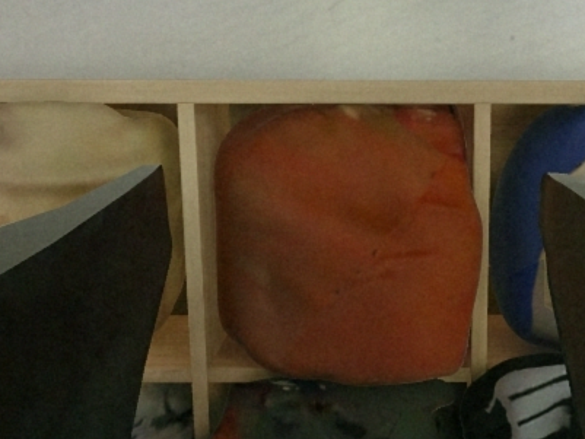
Along the viewing direction, how far away is the rust-red folded underwear at column 380, row 216? In centimetres, please. Roughly is fine. approx. 18cm
Tell me the distance between the camera and point column 3, row 423. In centimetres, please. Roughly is fine. approx. 7cm
Determine the distance from the rust-red folded underwear at column 380, row 216 to point column 258, row 337. In centimetres, please. Roughly is fine. approx. 5cm
Point column 384, row 130 or point column 568, row 325: which one is farther away from the camera? point column 384, row 130
What depth would a depth sensor at the camera report for point column 321, row 267? In centimetres, please. Roughly is fine. approx. 18cm
distance from camera to point column 258, row 337? In centimetres, please. Roughly is fine. approx. 19cm
I need to know if point column 358, row 406 is closer than 30cm to the camera. yes
Quick one: depth of point column 6, row 158? In centimetres, please. Roughly is fine. approx. 18cm
